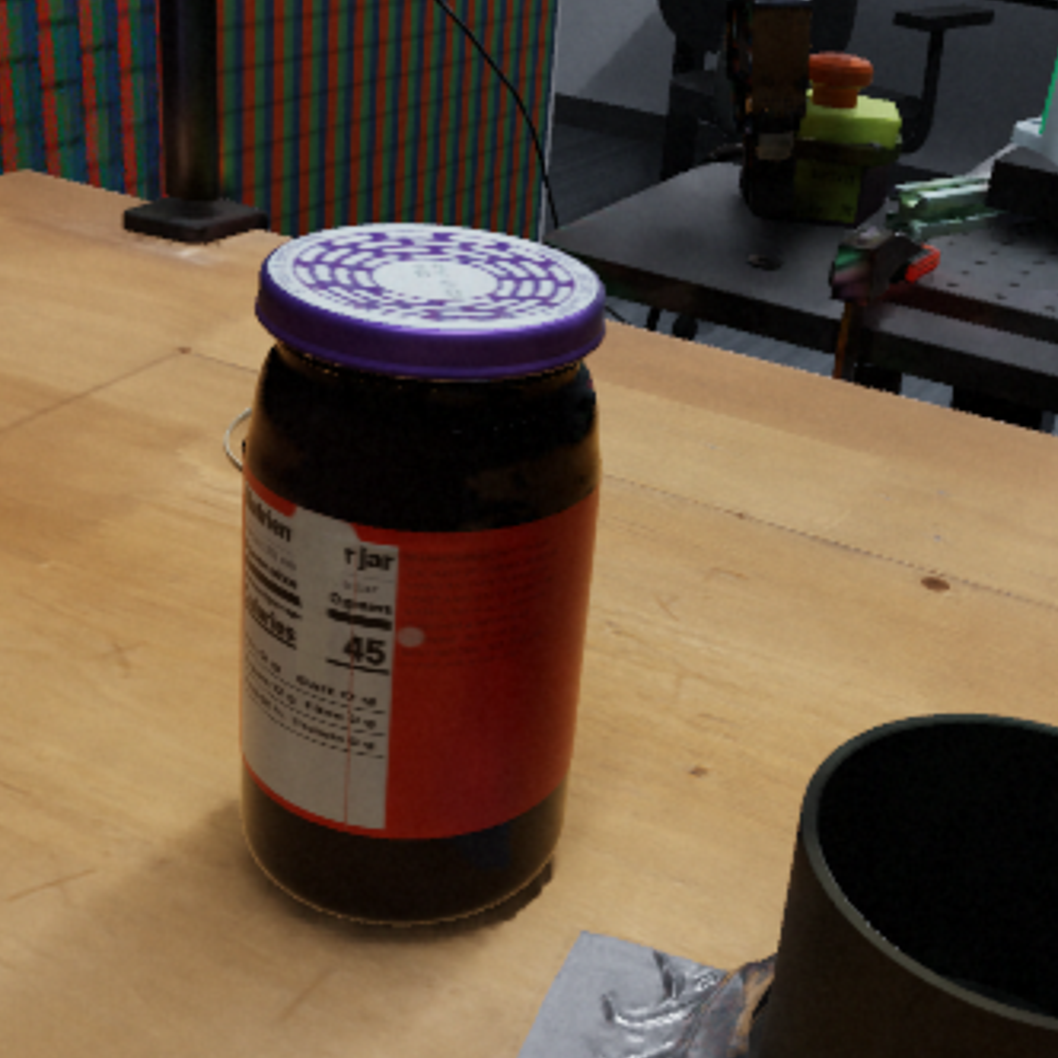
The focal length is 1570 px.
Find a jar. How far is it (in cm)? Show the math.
Position in the image: (415, 546)
Edges: (239, 625), (583, 647)
Apparent size = sqrt((583 - 239)**2 + (647 - 625)**2) = 345 px
Real size ~ 6.8 cm
Depth = focal length * real size / apparent size = 1570 * 6.8 / 345 = 30.9 cm
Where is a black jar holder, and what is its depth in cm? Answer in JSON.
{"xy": [1005, 881], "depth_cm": 31.1}
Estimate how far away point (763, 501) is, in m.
0.531
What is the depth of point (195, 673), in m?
0.401
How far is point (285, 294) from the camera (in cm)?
28.0
